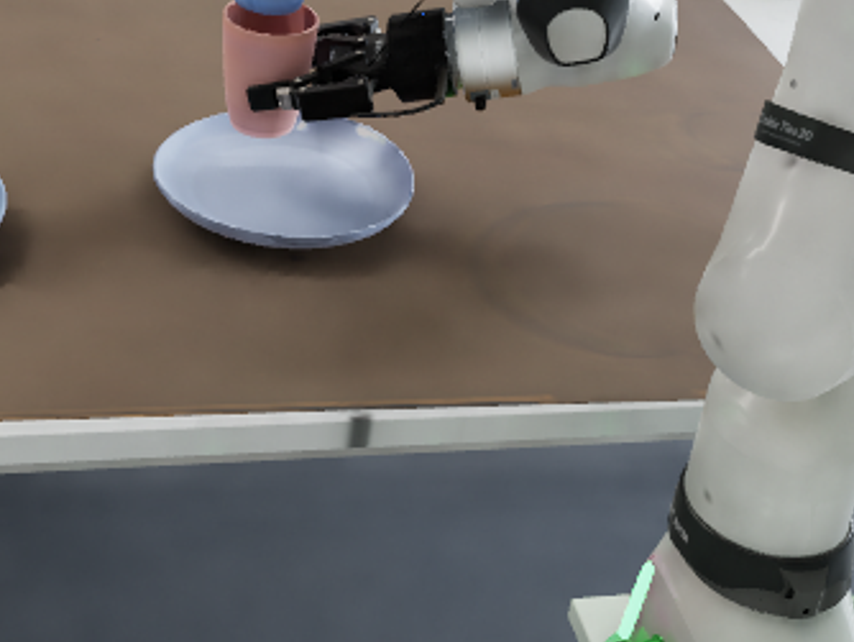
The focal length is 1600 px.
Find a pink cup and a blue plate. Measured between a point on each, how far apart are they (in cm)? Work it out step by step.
Pink cup: pixel (244, 60), depth ≈ 130.0 cm
Blue plate: pixel (279, 190), depth ≈ 137.4 cm
Offset across the image ≈ 11.0 cm
Depth offset = 137.4 − 130.0 = 7.4 cm
Total distance = √(offset across the image² + depth offset²) = √(11.0² + 7.4²) = 13.3 cm
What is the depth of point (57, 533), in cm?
204.4
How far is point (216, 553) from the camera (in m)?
2.050
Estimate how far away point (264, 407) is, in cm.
112.6
